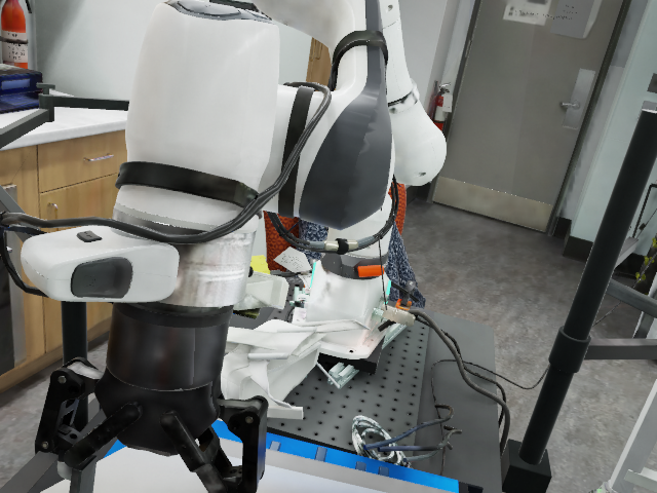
the point at (266, 53) distance to camera (inches)	13
depth of the point at (162, 37) (inches)	12
the point at (136, 390) distance from viewpoint (inches)	14
how much farther the point at (399, 282) is than the point at (201, 409) (inches)	54
